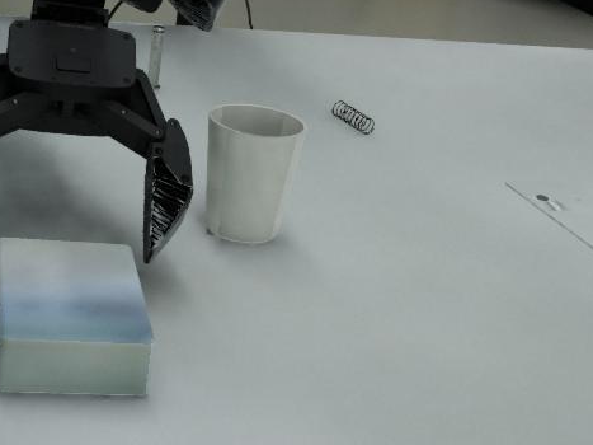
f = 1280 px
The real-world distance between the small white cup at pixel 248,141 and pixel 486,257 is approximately 208 millimetres.
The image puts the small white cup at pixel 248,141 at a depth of 850 millimetres.
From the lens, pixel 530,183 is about 1102 millimetres away.
